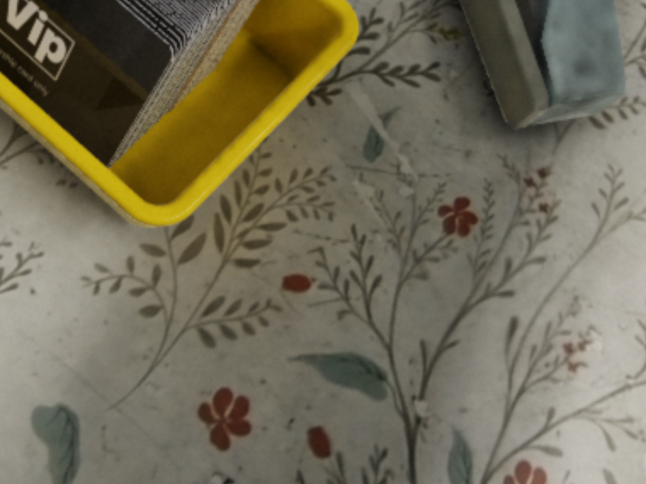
Input: What's the distance from my viewpoint to the stapler at x=519, y=22? Answer in a sentence.
Output: From the viewpoint of this photo, the stapler at x=519, y=22 is 11.3 in away.
Input: Please tell me the depth of the surface at x=262, y=225 as seen from the camera. Answer in a sentence.
Output: In this image, the depth of the surface at x=262, y=225 is roughly 10.5 in.
Input: How far would I have to move to get from the stapler at x=519, y=22 to the surface at x=289, y=146 in a straight line? Answer in a sentence.
Output: A straight line from the stapler at x=519, y=22 to the surface at x=289, y=146 would be 3.5 in long.
Input: ok so the surface at x=58, y=418 and the surface at x=490, y=140, which one is further away from the camera in this shot
Answer in a sentence.
Output: Checking the surface at x=58, y=418 against the surface at x=490, y=140, the farther from the camera turns out to be the surface at x=490, y=140.
Input: From the camera's point of view, is the surface at x=368, y=128 or the surface at x=175, y=63 farther away? Answer in a sentence.
Output: When the surface at x=175, y=63 and the surface at x=368, y=128 are compared by camera distance, the farther is the surface at x=368, y=128.
Input: Is the surface at x=289, y=146 in excess of 5 in from the lens?
Output: yes
